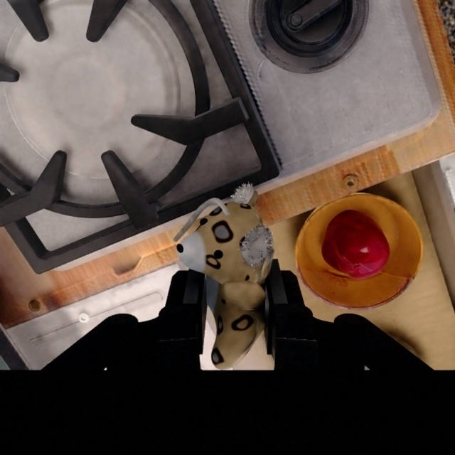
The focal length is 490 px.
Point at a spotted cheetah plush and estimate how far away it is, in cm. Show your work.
Pixel: (234, 284)
Endpoints: (210, 198), (256, 340)
Size in pixels = sqrt((256 - 210)**2 + (340 - 198)**2) = 149 px
True size ~ 5.7 cm
Depth = focal length * true size / size in pixels = 490 * 5.7 / 149 = 18.7 cm
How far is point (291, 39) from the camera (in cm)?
19.7
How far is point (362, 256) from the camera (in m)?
0.307
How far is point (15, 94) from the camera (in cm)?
21.9
